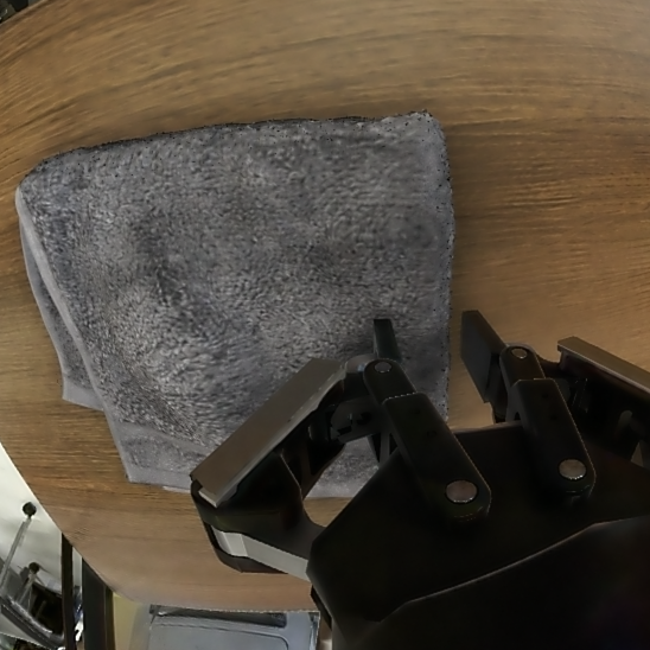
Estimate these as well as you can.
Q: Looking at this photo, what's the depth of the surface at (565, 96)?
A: 5.4 inches.
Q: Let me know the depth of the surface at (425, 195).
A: 5.1 inches.
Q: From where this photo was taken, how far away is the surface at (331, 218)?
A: 5.4 inches.
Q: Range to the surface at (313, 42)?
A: 5.2 inches.
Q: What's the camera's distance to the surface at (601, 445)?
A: 4.1 inches.
